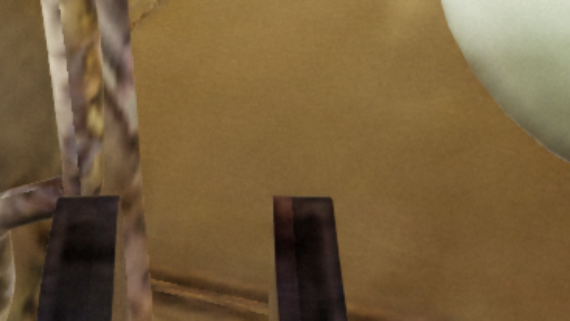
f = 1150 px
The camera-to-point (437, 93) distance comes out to five hundred nineteen millimetres.
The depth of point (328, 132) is four hundred ninety millimetres.
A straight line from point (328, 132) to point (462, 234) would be eighty-nine millimetres long.
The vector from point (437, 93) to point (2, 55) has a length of three hundred fifty-one millimetres.
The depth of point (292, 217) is one hundred thirty-four millimetres.
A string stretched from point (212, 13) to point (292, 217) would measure four hundred seventy-five millimetres.
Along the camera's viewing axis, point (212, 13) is six hundred millimetres out.
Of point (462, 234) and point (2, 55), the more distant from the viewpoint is point (462, 234).
